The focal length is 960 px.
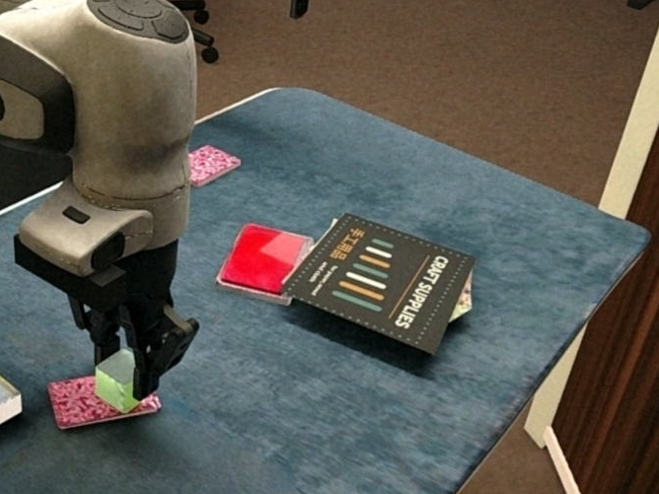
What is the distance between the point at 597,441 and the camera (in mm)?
1730

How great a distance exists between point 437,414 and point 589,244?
419 millimetres

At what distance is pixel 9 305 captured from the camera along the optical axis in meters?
0.975

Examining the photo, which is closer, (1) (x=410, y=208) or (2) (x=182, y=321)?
(2) (x=182, y=321)

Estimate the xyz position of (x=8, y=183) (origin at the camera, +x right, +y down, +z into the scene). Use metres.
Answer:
(-0.470, -0.093, 1.409)

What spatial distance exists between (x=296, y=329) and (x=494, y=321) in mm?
226

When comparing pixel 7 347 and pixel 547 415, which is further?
pixel 547 415

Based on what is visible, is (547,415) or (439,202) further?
(547,415)

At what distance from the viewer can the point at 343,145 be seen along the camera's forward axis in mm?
1370

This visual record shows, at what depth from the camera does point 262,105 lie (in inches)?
56.73

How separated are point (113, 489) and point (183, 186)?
26.6cm

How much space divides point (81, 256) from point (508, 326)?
54.3 cm

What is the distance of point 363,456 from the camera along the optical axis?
86.6cm

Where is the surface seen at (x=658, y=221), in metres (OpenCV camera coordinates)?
(0.534, -0.042, 1.551)

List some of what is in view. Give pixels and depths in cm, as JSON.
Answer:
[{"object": "black packaging card", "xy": [347, 267], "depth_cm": 105.7}, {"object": "flat sheet", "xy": [458, 311], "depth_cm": 102.5}]

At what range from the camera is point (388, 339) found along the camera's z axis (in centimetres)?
101.2

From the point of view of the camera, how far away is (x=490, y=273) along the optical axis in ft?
3.753

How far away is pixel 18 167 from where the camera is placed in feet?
4.522
